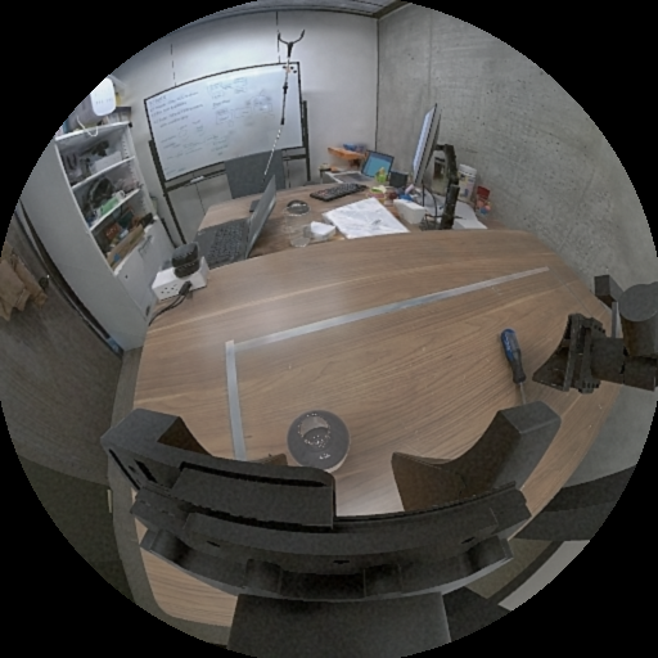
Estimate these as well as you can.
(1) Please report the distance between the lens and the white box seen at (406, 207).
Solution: That's 0.759 m.
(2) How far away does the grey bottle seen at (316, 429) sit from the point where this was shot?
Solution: Around 0.287 m.
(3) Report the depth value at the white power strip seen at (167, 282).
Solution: Maybe 0.443 m.
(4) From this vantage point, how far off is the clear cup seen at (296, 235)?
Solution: Roughly 0.646 m from the viewpoint.
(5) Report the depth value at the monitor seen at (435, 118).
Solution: About 0.536 m.
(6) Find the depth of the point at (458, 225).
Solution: 0.744 m, roughly.
